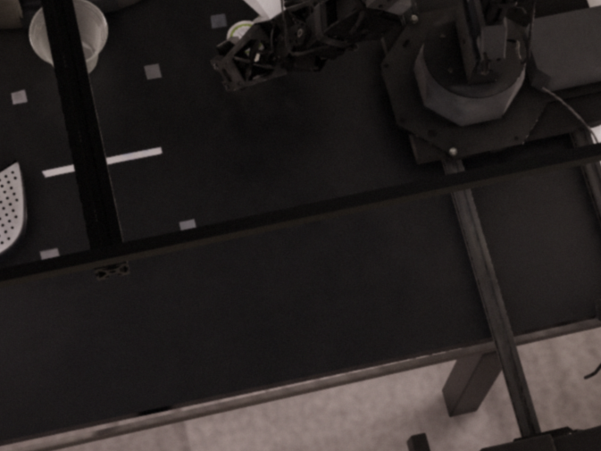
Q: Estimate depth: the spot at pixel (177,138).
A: Approximately 1.83 metres.
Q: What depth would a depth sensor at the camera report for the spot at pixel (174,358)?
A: Approximately 1.73 metres.
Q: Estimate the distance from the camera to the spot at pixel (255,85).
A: Approximately 1.86 metres.
